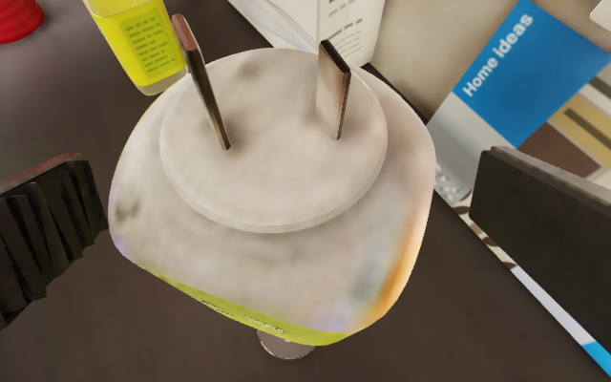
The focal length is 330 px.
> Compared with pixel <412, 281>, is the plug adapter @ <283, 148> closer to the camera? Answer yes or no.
Yes
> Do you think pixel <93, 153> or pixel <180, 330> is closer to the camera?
Pixel <180, 330>
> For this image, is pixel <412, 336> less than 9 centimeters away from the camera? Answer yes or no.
No
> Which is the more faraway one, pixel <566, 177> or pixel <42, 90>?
Pixel <42, 90>
